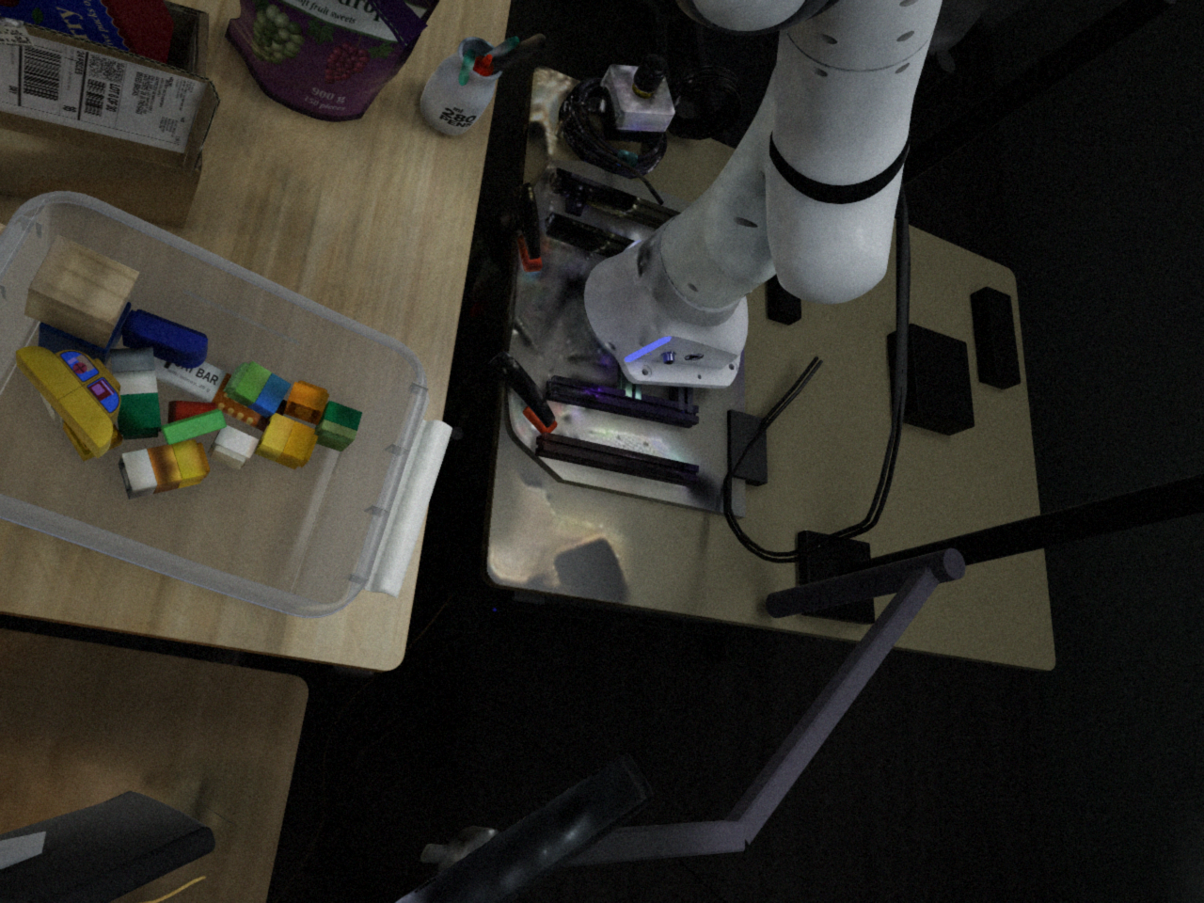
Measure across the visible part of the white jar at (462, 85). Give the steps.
True span ~ 6.4 cm
Endpoints: (436, 68), (489, 103)
Span in pixels = sqrt((489 - 436)**2 + (103 - 68)**2) = 64 px
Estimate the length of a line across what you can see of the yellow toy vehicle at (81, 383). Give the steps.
True span ~ 5.0 cm
Endpoints: (53, 408), (103, 365)
Span in pixels = sqrt((103 - 53)**2 + (408 - 365)**2) = 66 px
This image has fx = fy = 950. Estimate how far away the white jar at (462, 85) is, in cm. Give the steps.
Distance = focal length * true span / span in pixels = 950 * 6.4 / 64 = 95.0 cm
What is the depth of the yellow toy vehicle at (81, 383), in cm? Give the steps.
Distance = focal length * true span / span in pixels = 950 * 5.0 / 66 = 72.0 cm
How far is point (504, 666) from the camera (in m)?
1.842
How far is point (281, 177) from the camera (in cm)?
94.3
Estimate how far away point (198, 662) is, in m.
0.907
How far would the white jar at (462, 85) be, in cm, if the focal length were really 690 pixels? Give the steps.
Distance = focal length * true span / span in pixels = 690 * 6.4 / 64 = 69.0 cm
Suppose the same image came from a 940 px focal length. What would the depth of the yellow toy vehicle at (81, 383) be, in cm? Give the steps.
Distance = focal length * true span / span in pixels = 940 * 5.0 / 66 = 71.2 cm
